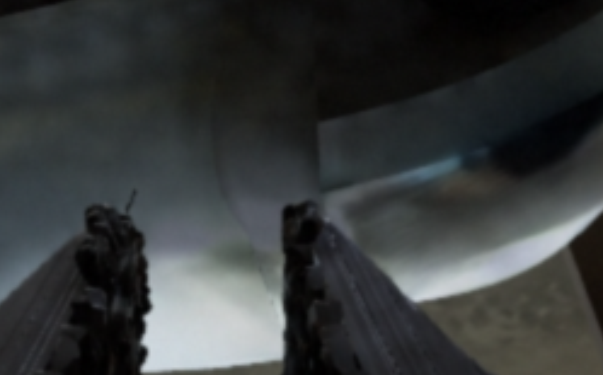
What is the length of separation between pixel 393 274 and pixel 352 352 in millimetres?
93

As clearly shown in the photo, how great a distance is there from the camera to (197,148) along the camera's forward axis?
0.496 ft

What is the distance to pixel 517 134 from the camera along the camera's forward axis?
142 millimetres

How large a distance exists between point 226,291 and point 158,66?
0.120 feet

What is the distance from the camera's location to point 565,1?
0.489 ft

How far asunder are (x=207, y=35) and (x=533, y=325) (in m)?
1.348

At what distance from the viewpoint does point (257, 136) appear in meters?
0.148

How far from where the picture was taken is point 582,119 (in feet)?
0.477

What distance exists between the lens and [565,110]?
0.470 ft

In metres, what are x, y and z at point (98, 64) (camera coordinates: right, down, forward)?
(-0.033, -0.020, 0.165)

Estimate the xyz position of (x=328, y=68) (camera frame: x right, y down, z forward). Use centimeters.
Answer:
(0.4, -1.7, 15.1)

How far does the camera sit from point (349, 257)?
8.3cm

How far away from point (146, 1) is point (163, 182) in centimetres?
3.9

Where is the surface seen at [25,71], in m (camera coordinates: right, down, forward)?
(-0.046, -0.019, 0.170)

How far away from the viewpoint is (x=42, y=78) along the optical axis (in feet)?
0.547

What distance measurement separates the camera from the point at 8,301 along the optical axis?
0.236 feet
